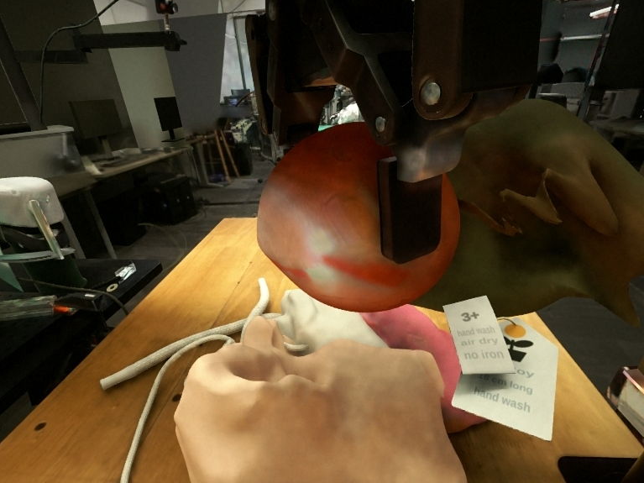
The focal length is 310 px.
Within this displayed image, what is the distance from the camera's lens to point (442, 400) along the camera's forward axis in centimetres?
28.6

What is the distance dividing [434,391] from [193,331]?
31.8 centimetres

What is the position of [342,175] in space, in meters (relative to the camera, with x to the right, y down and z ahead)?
(0.008, -0.024, 0.110)

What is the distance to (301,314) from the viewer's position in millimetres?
331

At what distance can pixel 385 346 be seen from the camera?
1.014ft

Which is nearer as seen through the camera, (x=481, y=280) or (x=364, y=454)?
(x=481, y=280)

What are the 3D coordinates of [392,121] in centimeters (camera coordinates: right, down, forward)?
(1.9, -3.2, 8.1)

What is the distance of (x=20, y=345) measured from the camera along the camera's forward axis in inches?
18.30

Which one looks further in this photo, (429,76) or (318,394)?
(318,394)

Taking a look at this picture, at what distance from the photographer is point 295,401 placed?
0.590 feet

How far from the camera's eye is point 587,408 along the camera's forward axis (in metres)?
0.301

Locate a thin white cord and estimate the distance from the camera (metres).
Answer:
[147, 407], 0.315 metres

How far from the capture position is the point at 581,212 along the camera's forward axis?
0.119 meters

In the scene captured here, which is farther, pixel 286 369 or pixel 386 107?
pixel 286 369

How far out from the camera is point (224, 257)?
0.614 meters

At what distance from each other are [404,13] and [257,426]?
0.629 ft

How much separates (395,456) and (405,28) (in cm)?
26.3

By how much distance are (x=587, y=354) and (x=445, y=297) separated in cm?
181.0
